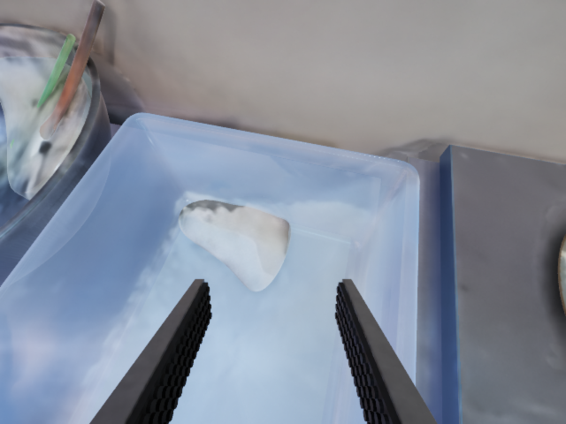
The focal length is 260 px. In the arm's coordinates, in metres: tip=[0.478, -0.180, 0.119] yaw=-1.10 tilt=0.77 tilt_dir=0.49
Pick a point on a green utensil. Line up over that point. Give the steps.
Green utensil: at (65, 50)
Where the gripper would land: (282, 323)
Error right in the picture ≈ -0.259 m
Error up in the picture ≈ 0.296 m
Picture right, in the arm's axes = (cos(yaw), sin(yaw)) = (cos(-1.10), sin(-1.10)) = (0.454, -0.891)
Picture up, in the arm's axes = (-sin(yaw), cos(yaw)) = (0.891, 0.454)
Move = error right × picture right + error up × picture up = -0.259 × (0.454, -0.891) + 0.296 × (0.891, 0.454) = (0.146, 0.365) m
New position = tip + move = (0.478, -0.180) + (0.146, 0.365) = (0.624, 0.185) m
Distance to move = √(0.146² + 0.365²) = 0.393 m
Lined up to begin with (within 0.02 m)? 0.393 ≥ 0.02, so no
